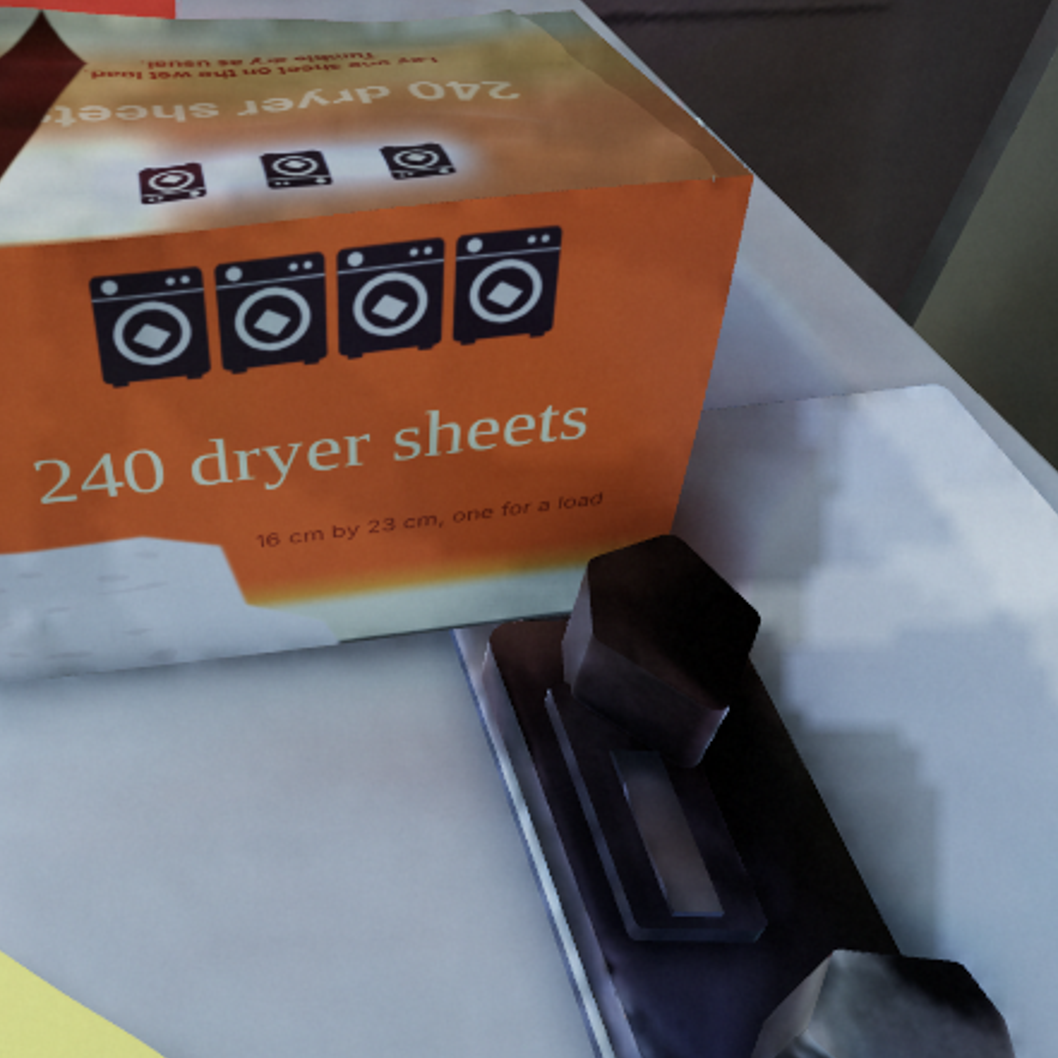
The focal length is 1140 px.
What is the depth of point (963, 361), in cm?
128.4
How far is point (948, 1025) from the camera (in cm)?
18.9
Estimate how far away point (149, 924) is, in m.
0.247
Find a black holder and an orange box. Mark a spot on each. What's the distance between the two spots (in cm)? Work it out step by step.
Black holder: pixel (756, 939), depth: about 23.4 cm
Orange box: pixel (478, 269), depth: about 22.3 cm
Gap across the image: about 14.7 cm
Depth gap = 23.4 - 22.3 = 1.1 cm
Distance = sqrt(gap across the image^2 + depth gap^2) = sqrt(14.7^2 + 1.1^2) = 14.7 cm
